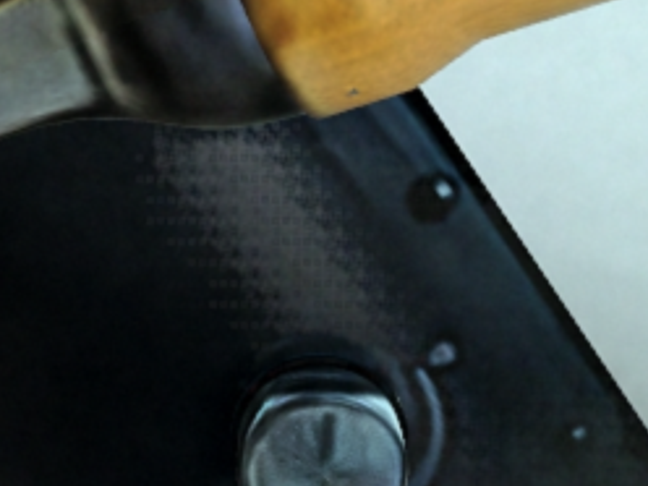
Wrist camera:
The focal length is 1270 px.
the surface at [458, 461] depth value: 32 centimetres
camera depth of the surface at [583, 207]: 31 centimetres
d(the surface at [583, 207], the stove knob at pixel [317, 466]): 9 centimetres
nearest to cam (the surface at [6, 24]|the stove knob at pixel [317, 466]): The surface at [6, 24]
range to the surface at [116, 283]: 30 centimetres
measured distance the surface at [116, 283] to the surface at [500, 424]: 10 centimetres
the surface at [469, 92] camera depth: 30 centimetres
